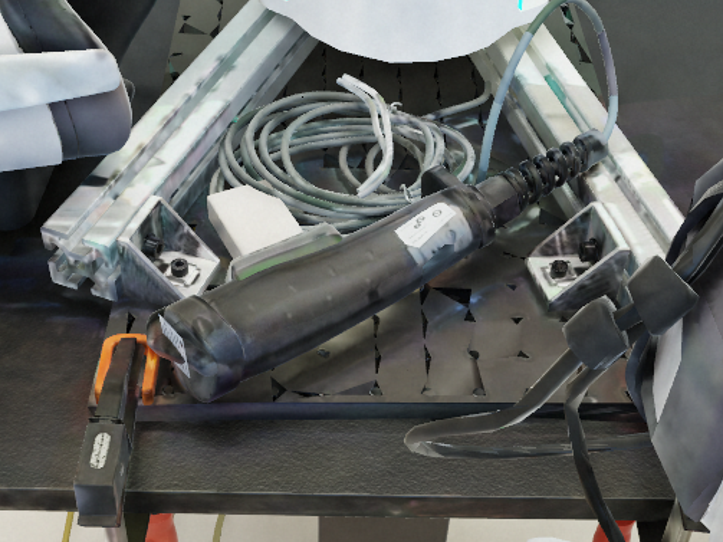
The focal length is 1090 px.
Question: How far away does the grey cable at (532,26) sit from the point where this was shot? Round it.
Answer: Approximately 0.56 m.

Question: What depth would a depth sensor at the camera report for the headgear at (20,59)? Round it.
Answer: Approximately 0.50 m.

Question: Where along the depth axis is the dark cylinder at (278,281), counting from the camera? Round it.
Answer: Approximately 0.52 m.

